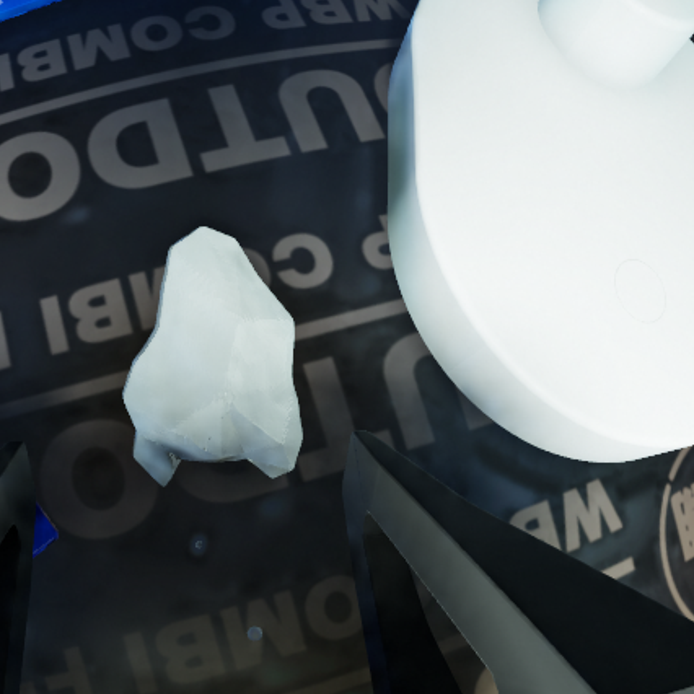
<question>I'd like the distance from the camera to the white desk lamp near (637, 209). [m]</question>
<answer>0.165</answer>
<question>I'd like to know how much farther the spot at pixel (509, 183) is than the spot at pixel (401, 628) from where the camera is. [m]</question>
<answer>0.058</answer>
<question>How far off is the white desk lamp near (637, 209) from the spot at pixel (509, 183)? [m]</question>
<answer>0.038</answer>
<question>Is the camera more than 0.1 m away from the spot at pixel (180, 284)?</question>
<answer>yes</answer>
